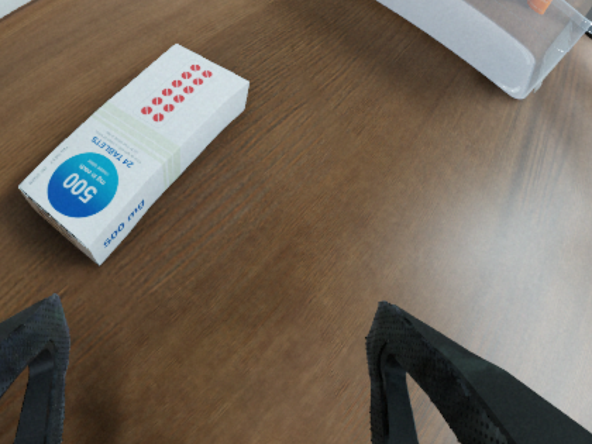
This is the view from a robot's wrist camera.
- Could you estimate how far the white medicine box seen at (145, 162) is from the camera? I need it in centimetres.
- 17 centimetres.
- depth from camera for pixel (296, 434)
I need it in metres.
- 0.16 metres.
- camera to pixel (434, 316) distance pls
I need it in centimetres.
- 20 centimetres.
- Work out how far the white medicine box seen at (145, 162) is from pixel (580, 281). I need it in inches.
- 11 inches.
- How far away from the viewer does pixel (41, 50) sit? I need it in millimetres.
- 213 millimetres.
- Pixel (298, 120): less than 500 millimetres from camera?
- Yep.
